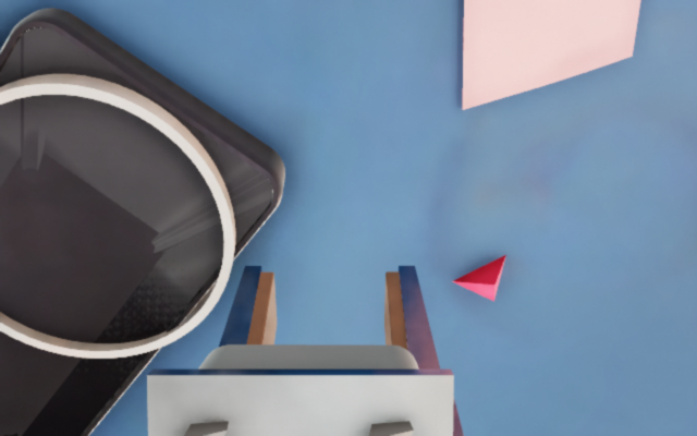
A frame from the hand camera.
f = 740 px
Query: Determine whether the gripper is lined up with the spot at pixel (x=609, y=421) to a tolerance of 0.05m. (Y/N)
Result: N.
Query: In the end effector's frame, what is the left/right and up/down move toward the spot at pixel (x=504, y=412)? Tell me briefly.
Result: The gripper should go 0.057m right and 0.077m down.
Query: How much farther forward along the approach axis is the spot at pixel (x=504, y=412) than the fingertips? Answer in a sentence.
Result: The approach-axis offset between the TCP and the spot at pixel (x=504, y=412) is 0.044m.
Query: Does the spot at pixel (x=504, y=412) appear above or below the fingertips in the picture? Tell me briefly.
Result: The spot at pixel (x=504, y=412) appears below the fingertips in the picture.
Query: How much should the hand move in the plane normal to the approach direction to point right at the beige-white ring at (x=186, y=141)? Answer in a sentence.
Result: Pointing the fingers straight at the beige-white ring at (x=186, y=141) calls for a shift of 0.035m left and 0.029m up.
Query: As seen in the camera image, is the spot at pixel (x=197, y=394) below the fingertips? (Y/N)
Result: Y.
